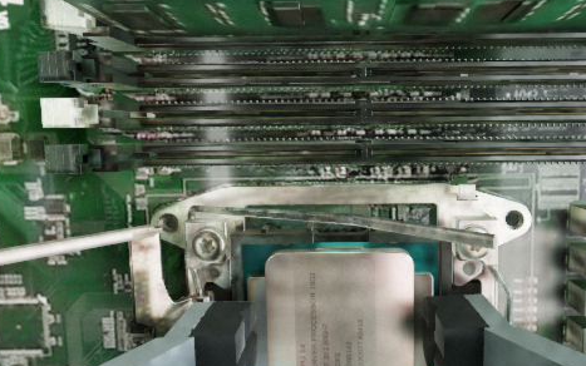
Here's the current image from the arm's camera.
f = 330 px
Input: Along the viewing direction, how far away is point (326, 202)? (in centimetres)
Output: Estimated at 9.1 centimetres.
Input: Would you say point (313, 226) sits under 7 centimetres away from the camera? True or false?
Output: False.
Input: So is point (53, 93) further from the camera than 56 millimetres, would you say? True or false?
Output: True.
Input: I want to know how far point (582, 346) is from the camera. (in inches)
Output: That's 3.2 inches.
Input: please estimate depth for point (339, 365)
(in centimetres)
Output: The camera is 9.0 centimetres from point (339, 365).
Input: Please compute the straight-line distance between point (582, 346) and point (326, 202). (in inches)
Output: Around 3.1 inches.
